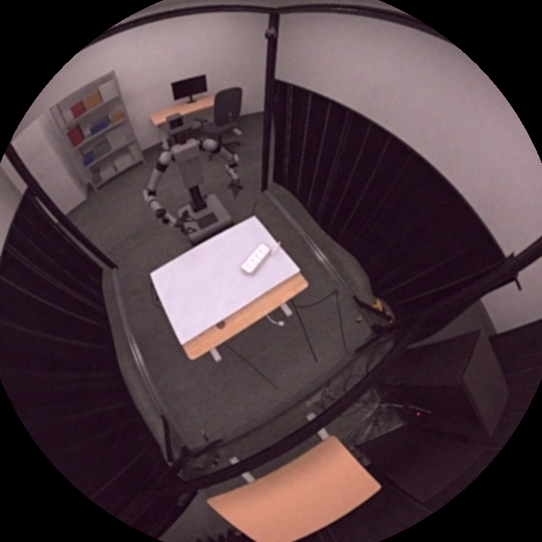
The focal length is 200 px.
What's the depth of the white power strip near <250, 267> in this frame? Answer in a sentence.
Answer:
It's about 3.8 ft away.
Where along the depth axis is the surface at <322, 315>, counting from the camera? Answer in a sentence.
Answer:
The surface at <322, 315> sits about 5.7 ft away.
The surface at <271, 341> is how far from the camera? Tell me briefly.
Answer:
Somewhere near 5.3 ft.
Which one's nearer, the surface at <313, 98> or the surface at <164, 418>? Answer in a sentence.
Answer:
The surface at <313, 98> is nearer.
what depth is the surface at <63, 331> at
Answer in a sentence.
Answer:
I'd estimate 2.6 ft.
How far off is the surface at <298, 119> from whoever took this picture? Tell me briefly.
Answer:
About 4.5 ft.
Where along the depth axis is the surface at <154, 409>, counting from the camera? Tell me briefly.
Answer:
4.1 ft from the camera.
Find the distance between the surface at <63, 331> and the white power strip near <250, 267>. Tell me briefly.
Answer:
Close to 4.6 ft.
